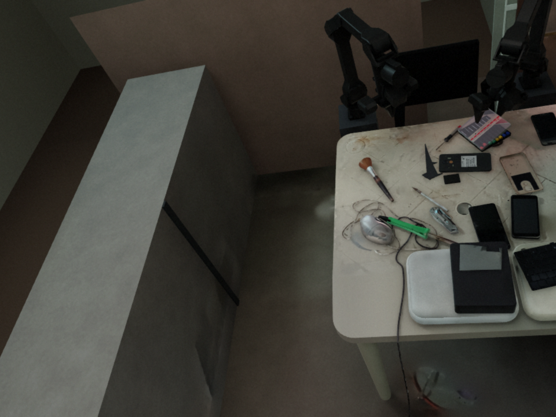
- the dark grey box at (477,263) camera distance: 1.2 m.
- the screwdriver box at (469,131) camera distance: 1.6 m.
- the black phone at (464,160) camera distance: 1.5 m.
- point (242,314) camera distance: 2.2 m.
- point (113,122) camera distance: 2.1 m.
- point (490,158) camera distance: 1.5 m.
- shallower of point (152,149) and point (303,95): Point (152,149).
